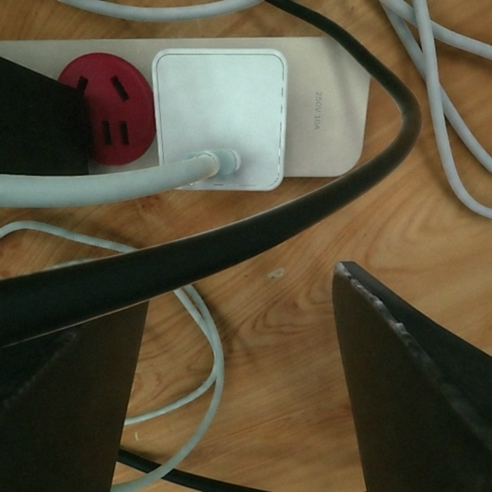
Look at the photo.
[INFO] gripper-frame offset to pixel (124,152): Left 4.2 centimeters / up 4.4 centimeters / forward 3.3 centimeters
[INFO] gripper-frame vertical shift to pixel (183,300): Down 2.7 centimeters
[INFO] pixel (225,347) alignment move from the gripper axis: Left 1.0 centimeters / down 6.5 centimeters
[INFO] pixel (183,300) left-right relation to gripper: Left
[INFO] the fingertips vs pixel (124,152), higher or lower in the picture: Lower
